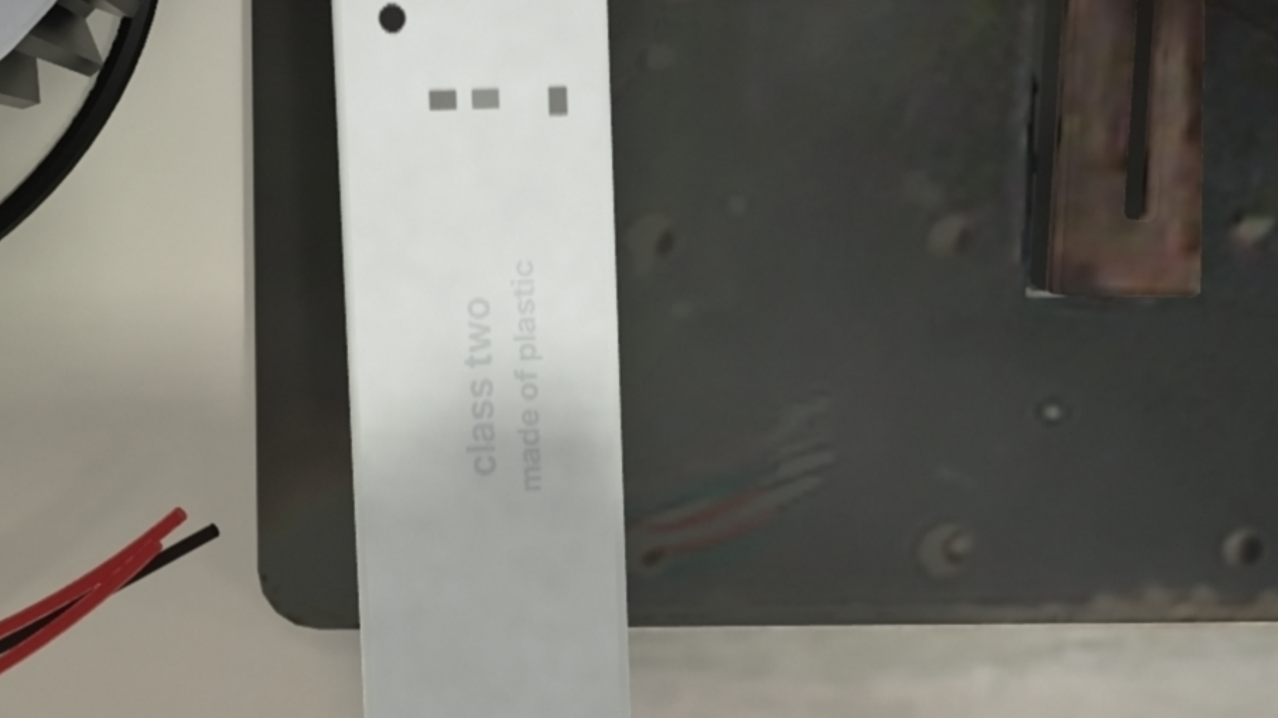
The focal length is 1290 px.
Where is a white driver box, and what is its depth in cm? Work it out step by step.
Location: (482, 694)
Edge pixels: (349, 383), (619, 372)
Size in the image = √((619 - 349)² + (383 - 372)²) = 270 px
True size ≈ 3.0 cm
Distance from the camera = focal length · true size / size in the image = 1290 · 3.0 / 270 = 14.3 cm
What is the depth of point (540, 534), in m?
0.143
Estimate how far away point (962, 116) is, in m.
0.165
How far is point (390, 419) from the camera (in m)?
0.142
